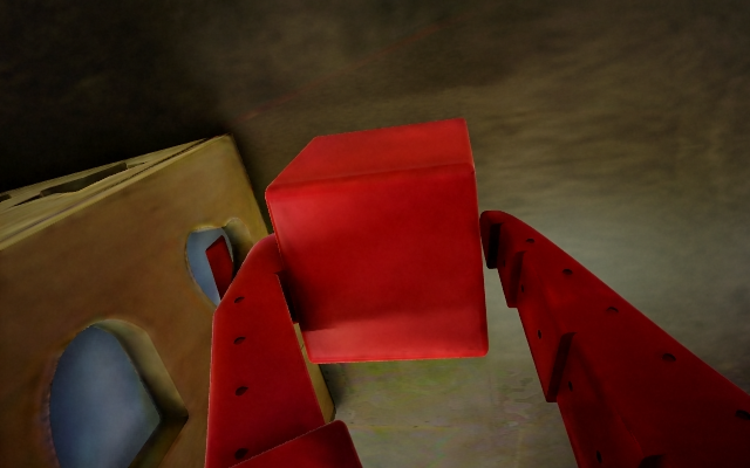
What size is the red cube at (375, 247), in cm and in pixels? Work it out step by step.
True size ≈ 4.9 cm
Edges: (365, 130), (385, 360)
Apparent size = √((385 - 365)² + (360 - 130)²) = 231 px
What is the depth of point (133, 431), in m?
0.130
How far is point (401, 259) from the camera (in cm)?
8.6
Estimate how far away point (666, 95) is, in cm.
16.3
